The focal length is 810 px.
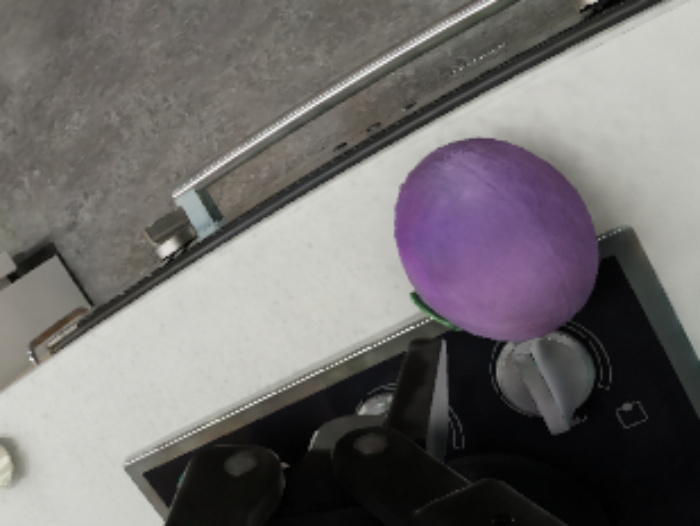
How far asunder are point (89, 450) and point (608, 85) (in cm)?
34.0

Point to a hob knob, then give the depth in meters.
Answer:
(547, 361), 0.323 meters

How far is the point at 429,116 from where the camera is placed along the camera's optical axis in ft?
1.507

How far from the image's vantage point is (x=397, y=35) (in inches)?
46.73

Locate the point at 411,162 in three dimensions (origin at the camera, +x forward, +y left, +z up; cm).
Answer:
(32.8, -2.4, 4.1)

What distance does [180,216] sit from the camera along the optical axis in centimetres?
61.8

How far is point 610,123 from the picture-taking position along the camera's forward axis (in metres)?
0.297

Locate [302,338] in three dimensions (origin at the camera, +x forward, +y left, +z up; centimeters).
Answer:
(37.3, 2.2, -3.5)

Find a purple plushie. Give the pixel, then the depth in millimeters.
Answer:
[488, 205], 264 millimeters

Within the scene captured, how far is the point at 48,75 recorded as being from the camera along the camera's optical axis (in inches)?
55.28

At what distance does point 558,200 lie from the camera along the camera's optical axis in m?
0.270

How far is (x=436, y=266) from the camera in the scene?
274 mm

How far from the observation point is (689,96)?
0.283 metres
